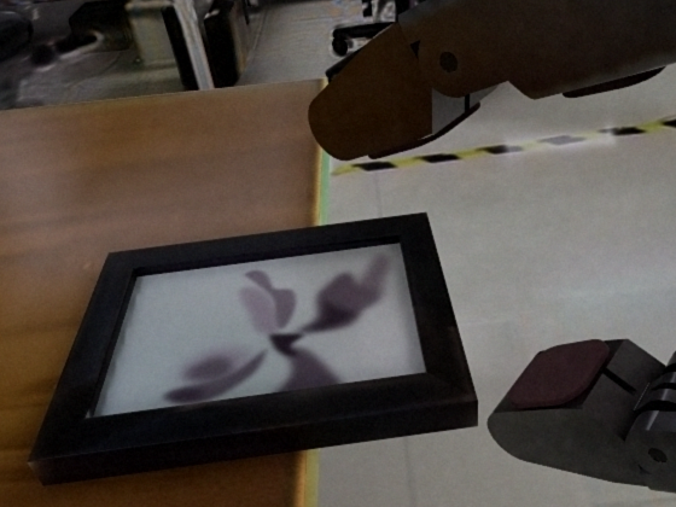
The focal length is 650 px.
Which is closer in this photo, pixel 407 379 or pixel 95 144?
pixel 407 379

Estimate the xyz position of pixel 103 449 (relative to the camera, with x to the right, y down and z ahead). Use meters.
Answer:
(-0.080, 0.067, 0.232)

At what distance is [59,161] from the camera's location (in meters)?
0.438

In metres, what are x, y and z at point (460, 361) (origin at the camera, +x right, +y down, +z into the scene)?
(0.045, 0.040, 0.240)

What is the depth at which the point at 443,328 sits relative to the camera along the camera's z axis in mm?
254

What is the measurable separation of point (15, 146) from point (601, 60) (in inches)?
17.27

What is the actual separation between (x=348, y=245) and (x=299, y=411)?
9.7 centimetres

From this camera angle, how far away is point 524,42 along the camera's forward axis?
0.131m

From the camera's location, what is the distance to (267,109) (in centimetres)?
46.3

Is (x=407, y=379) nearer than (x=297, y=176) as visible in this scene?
Yes

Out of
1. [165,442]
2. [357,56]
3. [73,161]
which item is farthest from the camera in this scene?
[73,161]

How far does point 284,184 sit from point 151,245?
82 mm

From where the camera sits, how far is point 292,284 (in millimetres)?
294

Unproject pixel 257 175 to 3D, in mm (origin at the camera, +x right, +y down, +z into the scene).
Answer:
(-48, -47, 392)

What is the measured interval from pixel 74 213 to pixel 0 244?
41mm

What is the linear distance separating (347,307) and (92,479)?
4.48 inches

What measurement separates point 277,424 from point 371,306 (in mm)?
69

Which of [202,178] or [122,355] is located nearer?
[122,355]

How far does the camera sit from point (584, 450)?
0.192 metres

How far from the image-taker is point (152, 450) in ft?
0.763

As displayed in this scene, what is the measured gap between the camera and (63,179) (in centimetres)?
41.8

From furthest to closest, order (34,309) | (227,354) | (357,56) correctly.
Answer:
1. (34,309)
2. (227,354)
3. (357,56)

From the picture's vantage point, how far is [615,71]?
0.122 meters
